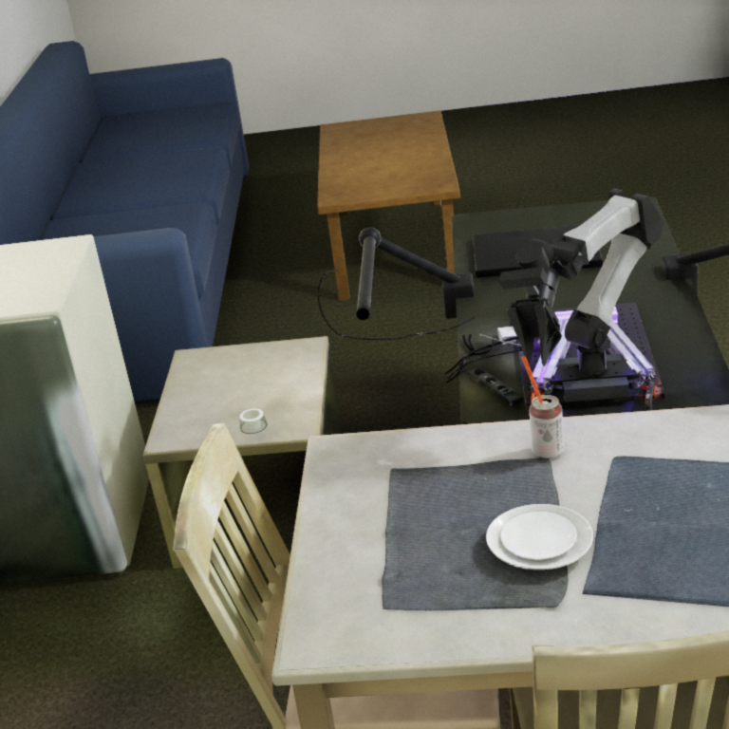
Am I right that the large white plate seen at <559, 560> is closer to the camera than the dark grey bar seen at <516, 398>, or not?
Yes.
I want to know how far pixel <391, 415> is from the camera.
From the viewpoint of this photo, pixel <391, 415> is 4.26m away.
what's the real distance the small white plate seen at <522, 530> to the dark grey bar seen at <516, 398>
Measured in 3D, the distance from the small white plate seen at <522, 530> to the dark grey bar seen at <516, 398> is 0.52m.
